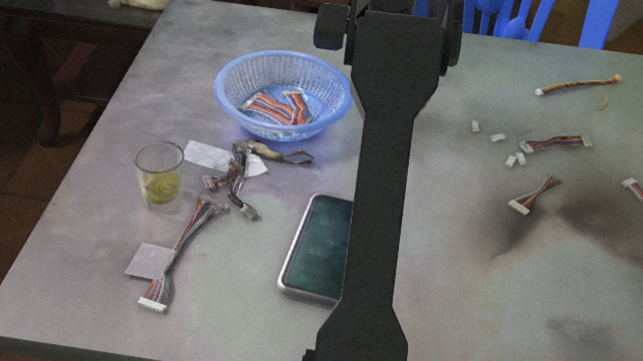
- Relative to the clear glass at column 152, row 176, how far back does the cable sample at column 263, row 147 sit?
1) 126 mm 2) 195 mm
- 1)
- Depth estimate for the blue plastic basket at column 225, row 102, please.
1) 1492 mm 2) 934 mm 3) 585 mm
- 2)
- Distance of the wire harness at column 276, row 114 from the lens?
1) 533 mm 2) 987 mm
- 2)
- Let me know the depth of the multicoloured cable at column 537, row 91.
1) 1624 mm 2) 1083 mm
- 2)
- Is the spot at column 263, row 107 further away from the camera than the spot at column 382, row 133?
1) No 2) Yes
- 2)
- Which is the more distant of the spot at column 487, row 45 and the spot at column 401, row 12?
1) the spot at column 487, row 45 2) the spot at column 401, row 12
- 1)
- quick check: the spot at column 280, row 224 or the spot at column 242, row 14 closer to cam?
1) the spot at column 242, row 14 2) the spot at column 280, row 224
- 2)
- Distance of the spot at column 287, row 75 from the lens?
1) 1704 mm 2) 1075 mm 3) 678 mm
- 2)
